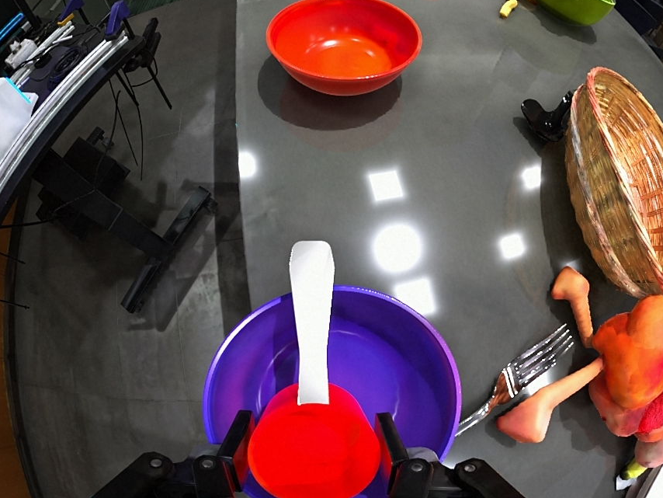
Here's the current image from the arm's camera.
<question>Please give the horizontal and the vertical move that line up the jaws with the red bowl seen at (354,29). I need it in cm.</question>
<answer>right: 3.8cm, up: 30.5cm</answer>
<question>Along the approach direction, how far must the gripper still advance to reach the red bowl seen at (354,29) (cm)?</question>
<answer>~15.2cm</answer>
<question>How much farther forward along the approach axis is the fork seen at (506,392) than the fingertips (cm)?</question>
<answer>~4.3cm</answer>
<question>how far should the hand go to the side and up or down to be in front of the brown wicker basket seen at (583,189)
I need it in cm.</question>
<answer>right: 19.8cm, up: 12.0cm</answer>
<question>I'm aiming for the fork seen at (506,392): left or right from here?</question>
<answer>right</answer>
